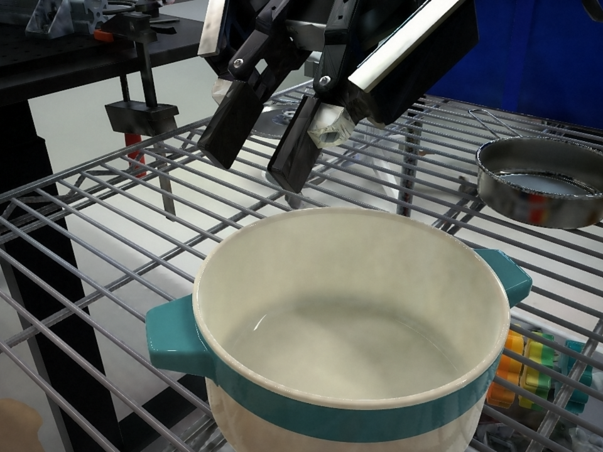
### Determine whether the point at (104, 365) or the small silver saucepan at (584, 179) is closer to the camera.
The small silver saucepan at (584, 179)

### Is the point at (80, 266) further back in the scene than the point at (223, 333)?
Yep

### What depth does the camera see the point at (319, 286) at, in centimetres? A rough figure will do.
Around 30 cm

